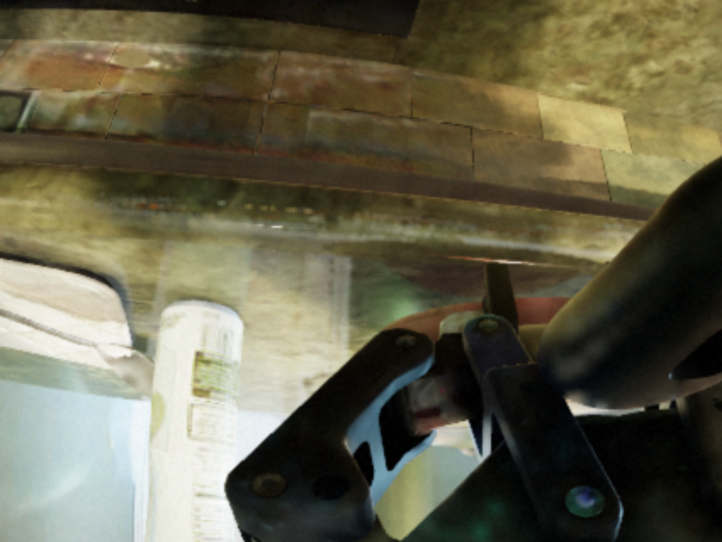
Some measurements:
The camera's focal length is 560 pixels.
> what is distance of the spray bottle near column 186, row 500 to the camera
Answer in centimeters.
27.2 centimeters
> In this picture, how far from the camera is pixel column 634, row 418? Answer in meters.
0.090 meters
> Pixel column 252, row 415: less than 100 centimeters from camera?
Nope
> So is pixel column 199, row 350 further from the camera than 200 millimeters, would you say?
Yep
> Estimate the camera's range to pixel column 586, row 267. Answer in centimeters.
26.9 centimeters
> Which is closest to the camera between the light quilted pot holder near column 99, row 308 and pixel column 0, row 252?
Pixel column 0, row 252
